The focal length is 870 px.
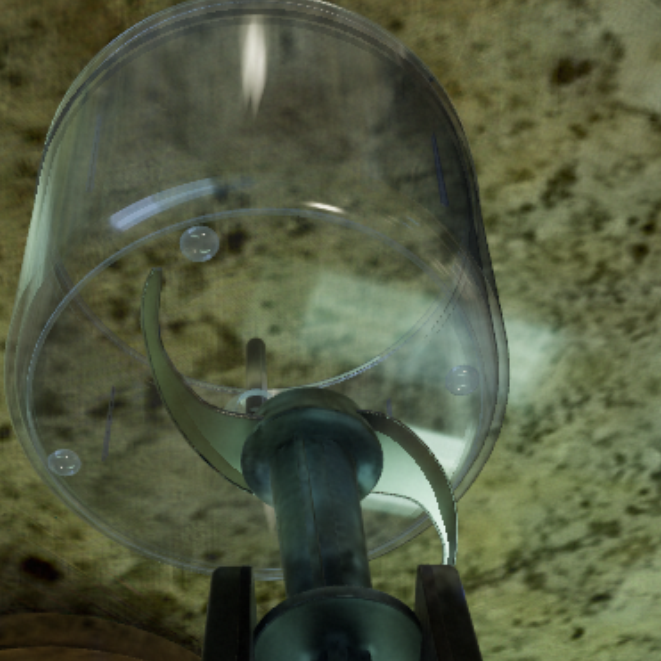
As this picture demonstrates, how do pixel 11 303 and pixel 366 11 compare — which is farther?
pixel 11 303

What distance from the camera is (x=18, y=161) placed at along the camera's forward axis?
0.260 metres

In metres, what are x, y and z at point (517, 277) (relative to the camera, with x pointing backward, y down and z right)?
(-0.292, -0.018, 0.062)

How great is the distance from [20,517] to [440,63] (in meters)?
0.231

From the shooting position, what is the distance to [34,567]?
0.354 m

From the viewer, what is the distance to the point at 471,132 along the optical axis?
0.264 metres

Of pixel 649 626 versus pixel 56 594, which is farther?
pixel 649 626

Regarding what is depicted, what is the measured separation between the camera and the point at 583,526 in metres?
0.357

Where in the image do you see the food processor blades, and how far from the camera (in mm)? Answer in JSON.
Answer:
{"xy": [357, 642], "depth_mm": 133}

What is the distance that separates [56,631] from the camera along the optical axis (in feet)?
1.171

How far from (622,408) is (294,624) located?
22.5cm

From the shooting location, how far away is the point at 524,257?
28.8 cm

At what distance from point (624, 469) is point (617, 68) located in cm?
15.8

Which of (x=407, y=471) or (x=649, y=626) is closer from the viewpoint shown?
(x=407, y=471)

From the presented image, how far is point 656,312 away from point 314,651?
0.693 feet

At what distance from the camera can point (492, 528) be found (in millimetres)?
355

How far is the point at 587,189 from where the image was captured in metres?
0.276

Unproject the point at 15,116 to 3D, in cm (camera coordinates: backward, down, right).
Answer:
(-25.3, -6.2, -9.2)
